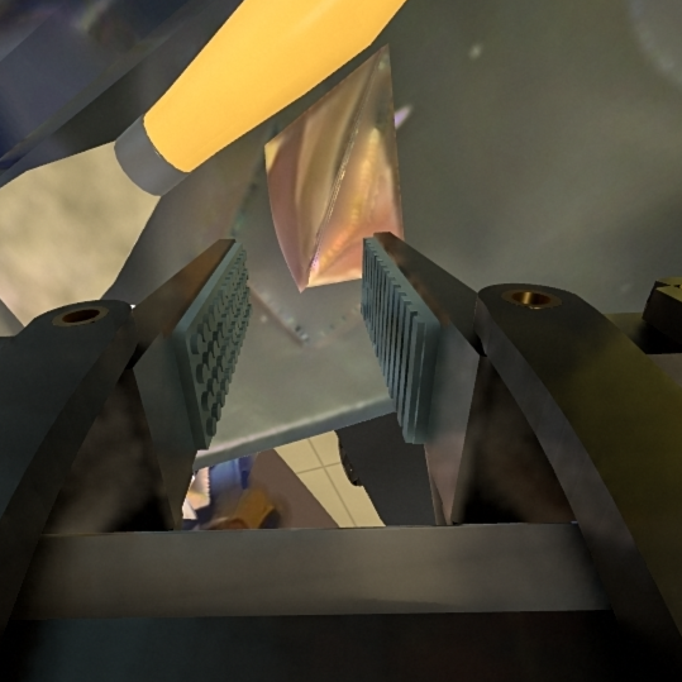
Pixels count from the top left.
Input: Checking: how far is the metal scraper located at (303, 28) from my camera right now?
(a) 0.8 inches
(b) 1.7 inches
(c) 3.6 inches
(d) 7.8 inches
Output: c
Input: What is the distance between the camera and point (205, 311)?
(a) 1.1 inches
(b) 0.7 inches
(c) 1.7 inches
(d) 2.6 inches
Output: d
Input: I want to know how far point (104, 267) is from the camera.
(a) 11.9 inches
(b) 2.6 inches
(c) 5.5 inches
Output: c
